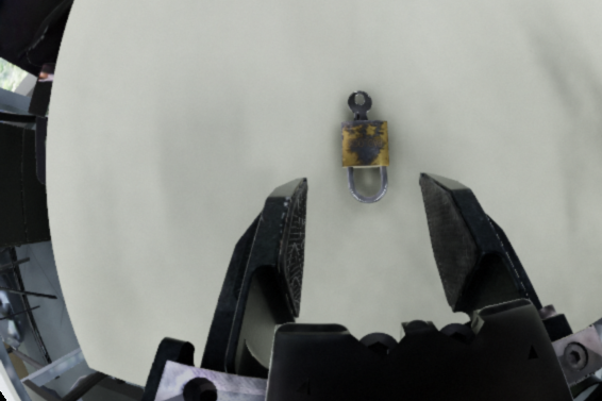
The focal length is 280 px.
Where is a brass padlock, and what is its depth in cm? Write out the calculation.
Location: (369, 141)
Opposite edges: (365, 92), (365, 203)
Size in the image = 203 - 92 = 111 px
Actual size ≈ 5.9 cm
Distance from the camera = focal length × actual size / size in the image = 280 × 5.9 / 111 = 14.9 cm
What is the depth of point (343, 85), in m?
0.156
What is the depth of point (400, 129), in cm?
15.4
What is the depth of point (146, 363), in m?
0.144
